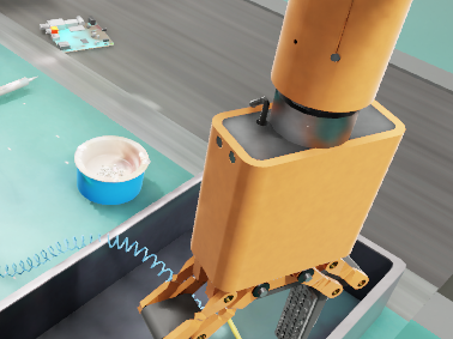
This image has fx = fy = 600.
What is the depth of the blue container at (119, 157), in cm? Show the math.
True size ≈ 7.9 cm
Edge pixels: (76, 170), (144, 170)
Size in the image = 144 - 76 = 68 px
Depth = focal length · true size / size in the image = 600 · 7.9 / 68 = 69.7 cm
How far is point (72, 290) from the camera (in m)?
0.57
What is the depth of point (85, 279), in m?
0.58
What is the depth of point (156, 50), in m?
1.02
